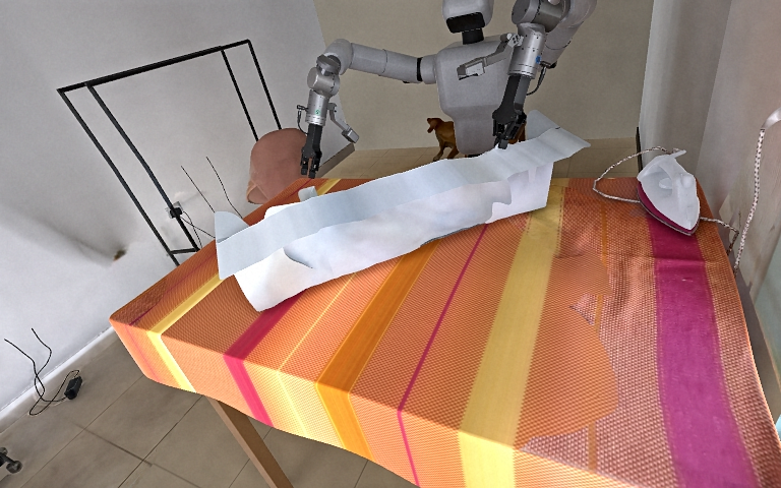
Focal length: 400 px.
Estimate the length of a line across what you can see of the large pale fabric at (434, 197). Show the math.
Physical size ≈ 72.4 cm
Edges: (218, 268), (574, 153)
Size in pixels = sqrt((574 - 218)^2 + (268 - 153)^2) = 374 px
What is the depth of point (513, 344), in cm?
67.9
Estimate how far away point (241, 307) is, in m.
0.936
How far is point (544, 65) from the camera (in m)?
0.811
